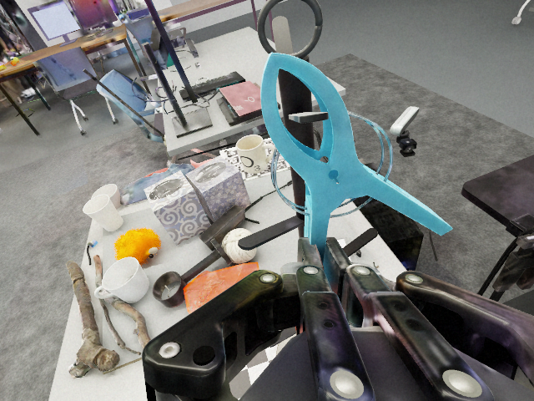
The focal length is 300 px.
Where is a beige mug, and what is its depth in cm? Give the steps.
Pixel: (254, 145)
Endpoints: (251, 134), (263, 171)
Apparent span = sqrt((263 - 251)^2 + (171 - 134)^2) = 39 px
Physical span ≈ 12.3 cm
Distance from the camera = focal length * physical span / apparent span = 300 * 12.3 / 39 = 94.6 cm
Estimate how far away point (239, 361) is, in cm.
10.4
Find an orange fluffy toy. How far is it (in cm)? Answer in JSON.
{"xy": [138, 248], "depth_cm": 73.1}
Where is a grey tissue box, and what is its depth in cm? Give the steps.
Pixel: (173, 209)
Endpoints: (162, 179), (191, 237)
Apparent span = sqrt((191 - 162)^2 + (237 - 179)^2) = 65 px
Physical span ≈ 17.2 cm
Distance from the camera = focal length * physical span / apparent span = 300 * 17.2 / 65 = 79.4 cm
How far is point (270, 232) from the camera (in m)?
0.23
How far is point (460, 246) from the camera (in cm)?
142.5
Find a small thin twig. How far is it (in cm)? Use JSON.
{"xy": [122, 342], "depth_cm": 61.6}
